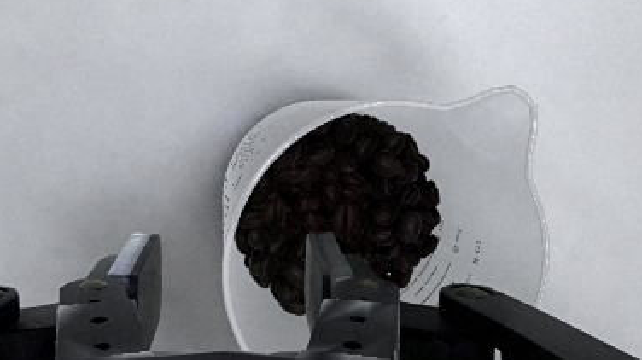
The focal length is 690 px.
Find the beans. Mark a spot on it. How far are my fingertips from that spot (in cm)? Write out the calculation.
Where the fingertips would meet: pixel (233, 266), depth ≈ 17.9 cm
Beans: pixel (405, 144), depth ≈ 21.5 cm
Ahead = object depth - fingertip depth = 21.5 - 17.9 = 3.6 cm
Right of the fingertips ≈ 5.3 cm
Down from the fingertips ≈ -3.0 cm
Total distance = sqrt(ahead^2 + right^2 + down^2) = sqrt(3.6^2 + 5.3^2 + (-3.0)^2) = 7.1 cm
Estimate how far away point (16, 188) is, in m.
0.24
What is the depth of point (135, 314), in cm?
10.6
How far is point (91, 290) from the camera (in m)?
0.13
